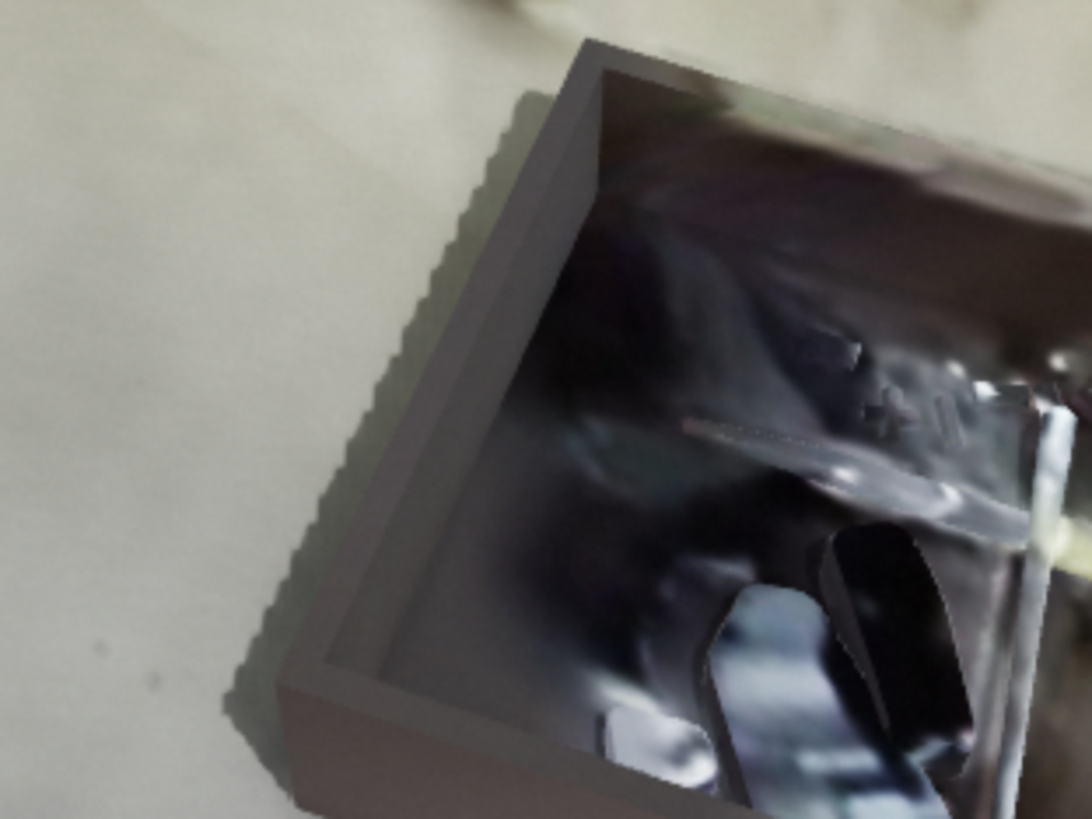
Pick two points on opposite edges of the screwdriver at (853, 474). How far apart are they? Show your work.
Actual size ~ 13.8 cm
Edge pixels: (683, 420), (1028, 531)
Apparent size = sqrt((1028 - 683)**2 + (531 - 420)**2) = 362 px
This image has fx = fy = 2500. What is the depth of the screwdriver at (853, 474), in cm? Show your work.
Depth = focal length * actual size / apparent size = 2500 * 13.8 / 362 = 95.3 cm
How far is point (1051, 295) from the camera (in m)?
0.992
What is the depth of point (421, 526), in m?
0.909
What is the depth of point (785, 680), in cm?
88.7
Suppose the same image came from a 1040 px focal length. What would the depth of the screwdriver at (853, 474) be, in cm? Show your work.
Depth = focal length * actual size / apparent size = 1040 * 13.8 / 362 = 39.6 cm
